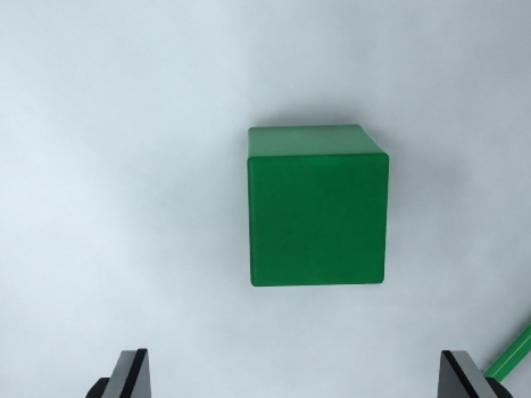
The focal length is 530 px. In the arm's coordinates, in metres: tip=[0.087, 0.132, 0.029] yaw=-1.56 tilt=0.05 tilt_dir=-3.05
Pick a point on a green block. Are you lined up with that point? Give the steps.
Green block: at (305, 173)
Going straight down, the gripper lands at: (278, 238)
Error right in the image ≈ 0.007 m
Error up in the image ≈ 0.048 m
Image right, in the arm's axes = (cos(yaw), sin(yaw)) = (cos(-1.56), sin(-1.56)) = (0.011, -1.000)
Image up, in the arm's axes = (-sin(yaw), cos(yaw)) = (1.000, 0.011)
Move = error right × image right + error up × image up = 0.007 × (0.011, -1.000) + 0.048 × (1.000, 0.011) = (0.048, -0.006) m
New position = tip + move = (0.087, 0.132) + (0.048, -0.006) = (0.135, 0.126) m
Length of the move = √(0.048² + (-0.006)²) = 0.048 m
Lined up (within 0.02 m)? 0.048 ≥ 0.02, so no
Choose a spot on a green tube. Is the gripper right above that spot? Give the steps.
Green tube: at (521, 347)
Going straight down, the gripper lands at: (278, 238)
Error right in the image ≈ 0.116 m
Error up in the image ≈ -0.053 m
Image right, in the arm's axes = (cos(yaw), sin(yaw)) = (cos(-1.56), sin(-1.56)) = (0.011, -1.000)
Image up, in the arm's axes = (-sin(yaw), cos(yaw)) = (1.000, 0.011)
Move = error right × image right + error up × image up = 0.116 × (0.011, -1.000) + (-0.053) × (1.000, 0.011) = (-0.052, -0.117) m
New position = tip + move = (0.087, 0.132) + (-0.052, -0.117) = (0.035, 0.015) m
Length of the move = √((-0.052)² + (-0.117)²) = 0.128 m
Lined up (within 0.02 m)? 0.128 ≥ 0.02, so no
